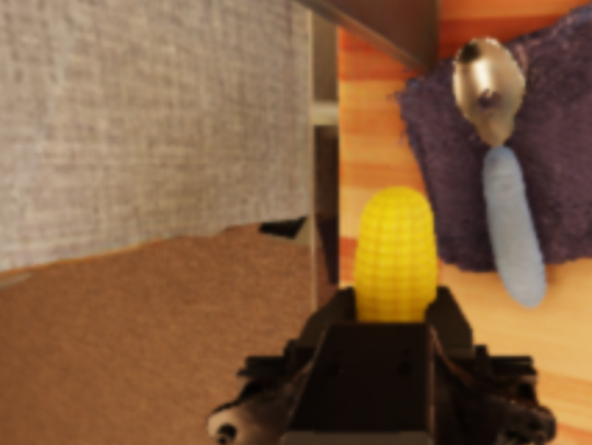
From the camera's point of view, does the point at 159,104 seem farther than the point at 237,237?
No

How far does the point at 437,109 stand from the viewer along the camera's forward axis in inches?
7.53

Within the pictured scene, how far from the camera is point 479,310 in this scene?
20.7 centimetres

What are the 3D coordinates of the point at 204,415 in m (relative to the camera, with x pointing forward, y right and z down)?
(1.273, -0.210, 0.529)

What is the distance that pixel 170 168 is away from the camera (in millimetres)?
211

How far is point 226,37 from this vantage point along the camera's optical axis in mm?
225

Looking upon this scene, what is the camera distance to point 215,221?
0.231m

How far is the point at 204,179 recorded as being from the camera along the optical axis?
22.4cm

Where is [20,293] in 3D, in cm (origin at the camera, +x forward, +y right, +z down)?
(167.2, -79.5, 22.5)

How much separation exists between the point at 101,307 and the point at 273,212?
1.299 metres

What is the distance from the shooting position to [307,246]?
94.2cm

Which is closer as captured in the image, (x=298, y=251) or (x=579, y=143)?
(x=579, y=143)

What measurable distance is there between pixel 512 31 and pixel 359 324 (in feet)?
0.512

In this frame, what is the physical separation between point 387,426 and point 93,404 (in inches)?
67.15

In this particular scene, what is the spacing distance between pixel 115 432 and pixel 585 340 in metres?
1.630

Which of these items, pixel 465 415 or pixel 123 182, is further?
pixel 123 182

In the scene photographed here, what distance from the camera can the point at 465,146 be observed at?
7.35 inches

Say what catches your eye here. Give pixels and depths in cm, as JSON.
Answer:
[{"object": "purple towel", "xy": [571, 98], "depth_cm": 15.2}, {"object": "yellow corn cob", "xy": [393, 223], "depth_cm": 14.3}, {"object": "spoon", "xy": [529, 268], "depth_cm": 17.1}]
